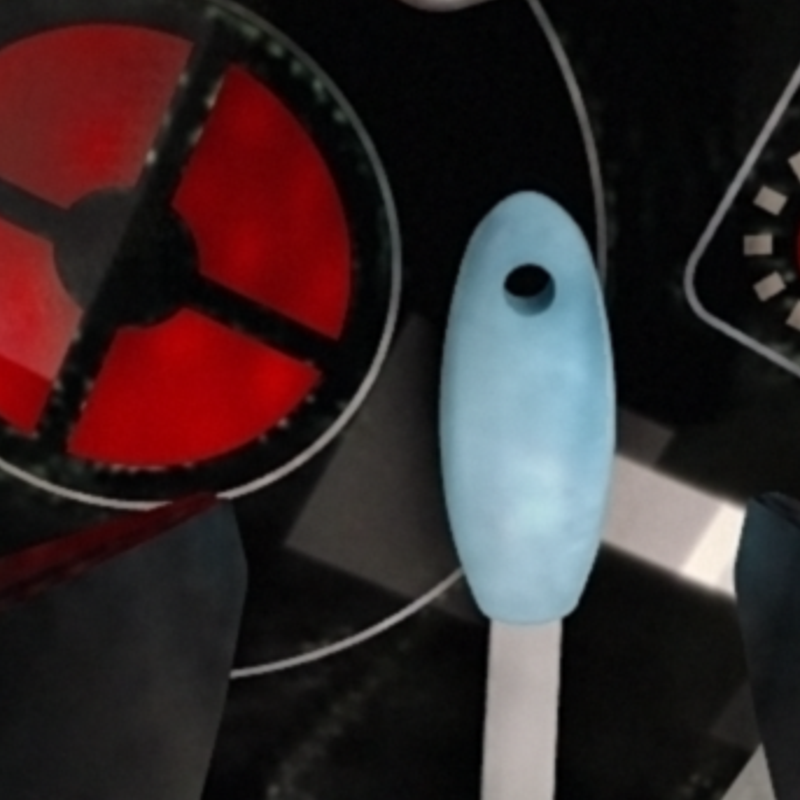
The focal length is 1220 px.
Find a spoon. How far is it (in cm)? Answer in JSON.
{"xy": [523, 572], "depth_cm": 13.8}
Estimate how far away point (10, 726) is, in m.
0.063
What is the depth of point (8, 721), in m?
0.063
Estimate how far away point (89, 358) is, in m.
0.141
